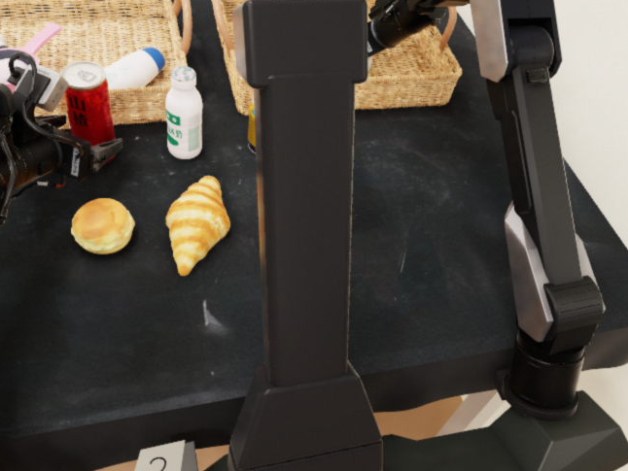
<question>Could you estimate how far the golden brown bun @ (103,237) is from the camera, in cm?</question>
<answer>It's about 73.4 centimetres away.</answer>
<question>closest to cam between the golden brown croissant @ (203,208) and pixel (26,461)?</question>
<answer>I'd say pixel (26,461).</answer>
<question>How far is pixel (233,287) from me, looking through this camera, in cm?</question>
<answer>About 76.3 centimetres from the camera.</answer>
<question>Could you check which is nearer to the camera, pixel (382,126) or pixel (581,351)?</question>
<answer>That would be pixel (581,351).</answer>
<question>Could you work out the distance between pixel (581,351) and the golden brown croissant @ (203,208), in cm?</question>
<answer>I'd say 48.4 centimetres.</answer>
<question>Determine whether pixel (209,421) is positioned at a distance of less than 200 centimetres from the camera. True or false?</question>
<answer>true</answer>
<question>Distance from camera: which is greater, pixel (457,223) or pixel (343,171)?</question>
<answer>It would be pixel (457,223).</answer>
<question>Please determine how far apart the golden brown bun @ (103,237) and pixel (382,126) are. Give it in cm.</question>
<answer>I'd say 48.5 centimetres.</answer>
